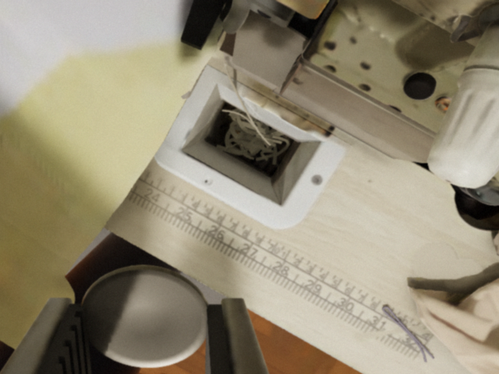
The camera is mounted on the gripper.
**gripper has to go right for the thin purple-grey strands? True or false?**
True.

**From the fingertips, how far forward (along the gripper axis) is the thin purple-grey strands? I need it in metres.**
0.174 m in the pointing direction.

